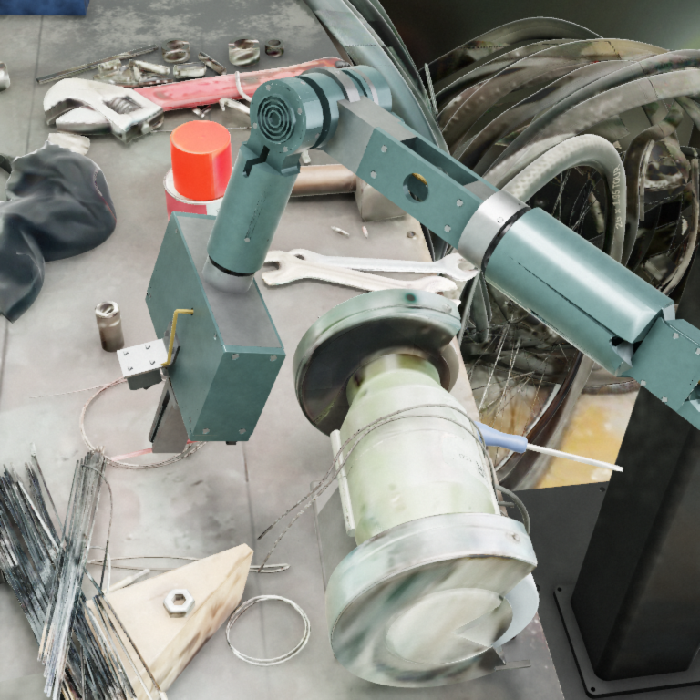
- the red handled adjustable wrench near (128,105) z distance from camera: 121.5 centimetres
- nearer to lens (pixel (646,651) / the bicycle wheel near (582,145)): pixel (646,651)
- depth of pixel (657,150): 216.2 centimetres
- camera range to pixel (477,218): 62.2 centimetres
- depth of the black rag near (70,200): 104.8 centimetres
- sensor-to-pixel (409,427) distance: 71.4 centimetres
